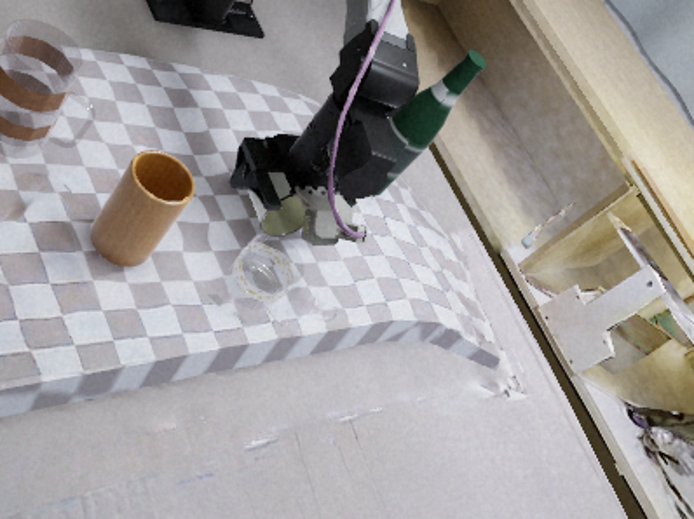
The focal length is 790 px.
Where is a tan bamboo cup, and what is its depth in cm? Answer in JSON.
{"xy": [147, 183], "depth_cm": 85.8}
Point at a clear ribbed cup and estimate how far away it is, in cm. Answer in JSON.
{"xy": [267, 274], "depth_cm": 96.8}
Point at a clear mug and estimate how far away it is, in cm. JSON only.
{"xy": [32, 82], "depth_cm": 78.1}
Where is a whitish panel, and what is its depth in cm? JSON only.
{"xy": [616, 347], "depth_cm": 131.1}
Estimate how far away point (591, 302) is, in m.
1.258
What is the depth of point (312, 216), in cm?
93.1
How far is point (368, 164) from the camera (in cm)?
85.4
